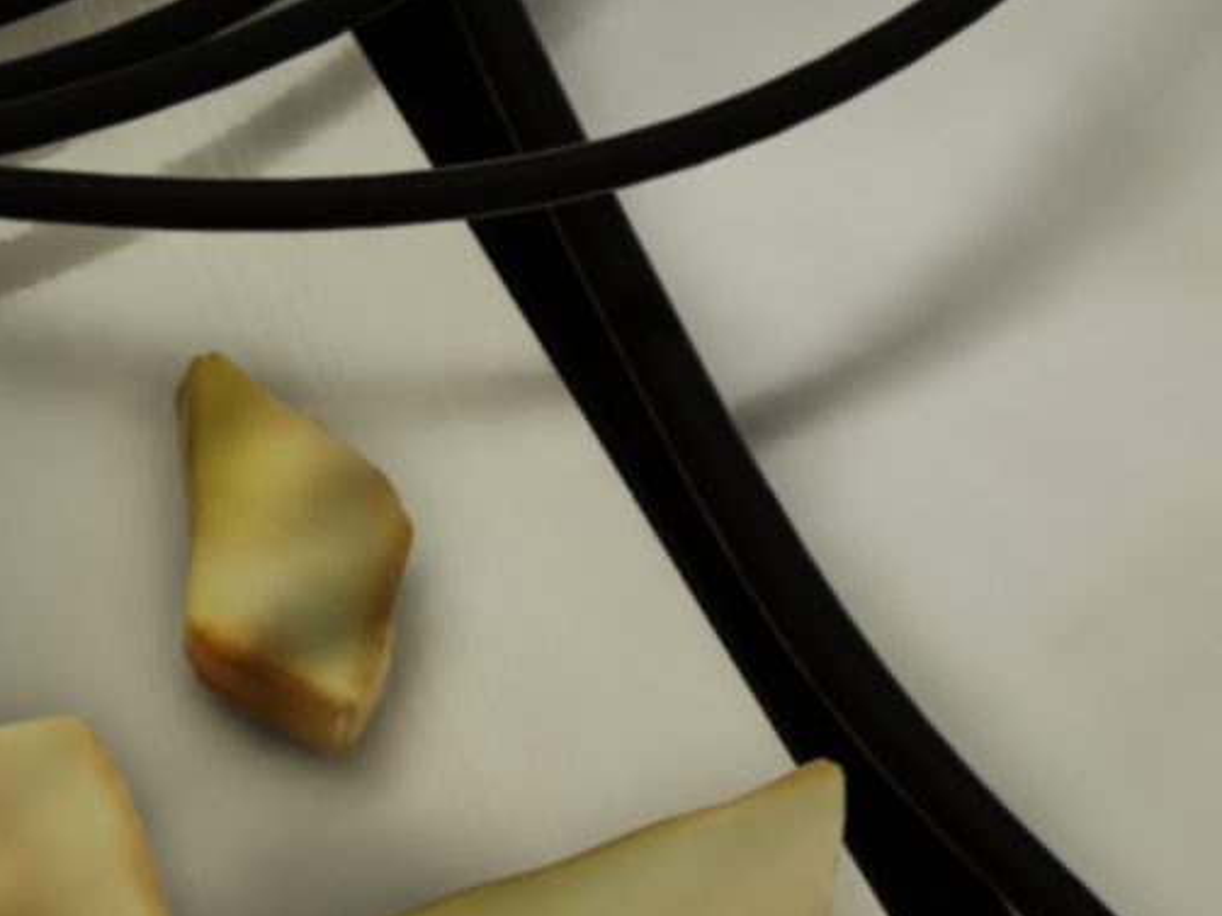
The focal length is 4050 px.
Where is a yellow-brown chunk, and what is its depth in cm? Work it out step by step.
Location: (317, 504)
Endpoints: (292, 408), (302, 738)
Span in pixels = sqrt((302 - 292)**2 + (738 - 408)**2) = 330 px
Physical span ~ 3.2 cm
Distance from the camera = focal length * physical span / span in pixels = 4050 * 3.2 / 330 = 39.3 cm
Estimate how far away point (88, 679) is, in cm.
39.3
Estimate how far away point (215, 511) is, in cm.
38.9
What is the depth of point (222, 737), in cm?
39.2
